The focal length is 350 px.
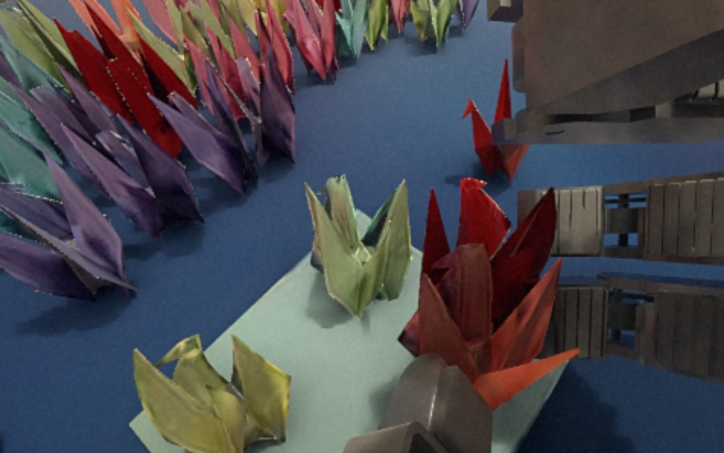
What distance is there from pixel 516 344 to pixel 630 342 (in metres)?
0.046

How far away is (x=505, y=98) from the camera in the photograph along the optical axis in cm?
21.2

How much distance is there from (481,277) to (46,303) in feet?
0.693

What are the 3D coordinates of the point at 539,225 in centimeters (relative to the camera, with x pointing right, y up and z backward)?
(5.0, 0.0, -9.1)

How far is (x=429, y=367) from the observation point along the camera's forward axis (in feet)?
0.274

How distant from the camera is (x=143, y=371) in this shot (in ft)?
0.330

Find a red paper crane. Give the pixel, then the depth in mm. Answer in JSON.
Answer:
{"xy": [482, 148], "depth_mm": 214}

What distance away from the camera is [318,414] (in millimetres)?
144

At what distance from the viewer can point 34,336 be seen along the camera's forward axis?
18.1 centimetres

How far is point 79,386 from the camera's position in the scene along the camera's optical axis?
16.4 cm

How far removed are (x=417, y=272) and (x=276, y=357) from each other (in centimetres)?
7.7

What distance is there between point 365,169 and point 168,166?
0.114 m

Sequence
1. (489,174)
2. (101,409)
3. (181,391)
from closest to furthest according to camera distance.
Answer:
1. (181,391)
2. (101,409)
3. (489,174)

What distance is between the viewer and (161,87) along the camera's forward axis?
0.705 ft

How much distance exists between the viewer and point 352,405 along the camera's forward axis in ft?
0.472

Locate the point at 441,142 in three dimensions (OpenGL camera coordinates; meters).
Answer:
(0.063, 0.062, -0.265)

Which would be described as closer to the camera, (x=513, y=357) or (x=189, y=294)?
(x=513, y=357)
